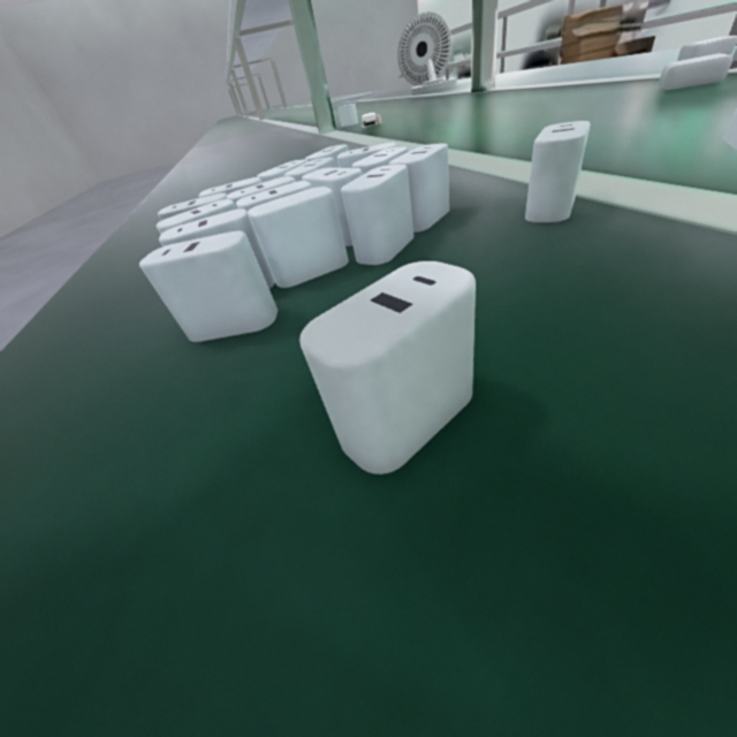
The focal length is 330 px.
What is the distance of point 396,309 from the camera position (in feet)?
0.255

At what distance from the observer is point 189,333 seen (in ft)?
0.536

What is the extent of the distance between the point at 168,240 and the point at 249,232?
39mm

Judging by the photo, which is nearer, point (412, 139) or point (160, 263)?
point (160, 263)

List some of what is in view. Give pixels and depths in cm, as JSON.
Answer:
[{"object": "white charger casing", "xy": [560, 190], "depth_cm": 18.3}]

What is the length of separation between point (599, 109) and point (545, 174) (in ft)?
1.230

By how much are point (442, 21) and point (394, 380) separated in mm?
2024

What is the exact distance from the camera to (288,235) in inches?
7.02

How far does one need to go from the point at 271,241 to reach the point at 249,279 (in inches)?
1.54

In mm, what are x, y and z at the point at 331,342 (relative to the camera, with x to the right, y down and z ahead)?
(-8, -6, 73)

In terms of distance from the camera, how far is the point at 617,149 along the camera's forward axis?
0.280 metres

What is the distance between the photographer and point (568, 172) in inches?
6.97

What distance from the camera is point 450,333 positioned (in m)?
0.082

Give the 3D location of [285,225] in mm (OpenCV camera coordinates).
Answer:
(-44, -76, 175)

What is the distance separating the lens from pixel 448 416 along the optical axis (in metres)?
0.100

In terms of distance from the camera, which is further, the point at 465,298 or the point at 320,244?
the point at 320,244

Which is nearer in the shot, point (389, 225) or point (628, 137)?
point (389, 225)

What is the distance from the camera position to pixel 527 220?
20.2cm
